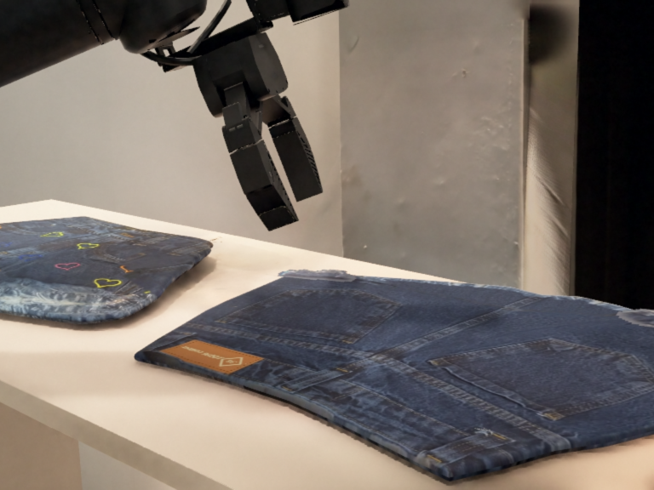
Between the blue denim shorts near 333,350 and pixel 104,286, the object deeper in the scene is pixel 104,286.
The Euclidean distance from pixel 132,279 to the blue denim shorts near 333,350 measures 0.258 m.
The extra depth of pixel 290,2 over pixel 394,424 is 0.242 m.
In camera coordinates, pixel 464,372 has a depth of 0.663 m.
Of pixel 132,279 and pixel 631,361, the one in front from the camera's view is pixel 631,361.
